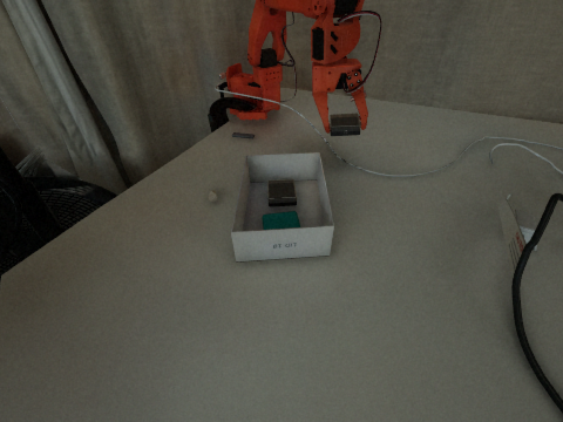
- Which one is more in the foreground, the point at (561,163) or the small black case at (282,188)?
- The small black case at (282,188) is the nearer one.
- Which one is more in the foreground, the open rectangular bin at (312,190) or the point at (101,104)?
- The open rectangular bin at (312,190) is the nearer one.
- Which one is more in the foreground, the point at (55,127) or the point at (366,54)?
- The point at (366,54) is the nearer one.
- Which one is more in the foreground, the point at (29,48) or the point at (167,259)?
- The point at (167,259) is the nearer one.
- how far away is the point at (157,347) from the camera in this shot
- It's roughly 10.4 in from the lens.
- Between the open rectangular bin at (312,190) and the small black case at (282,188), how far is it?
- Approximately 2.0 in.
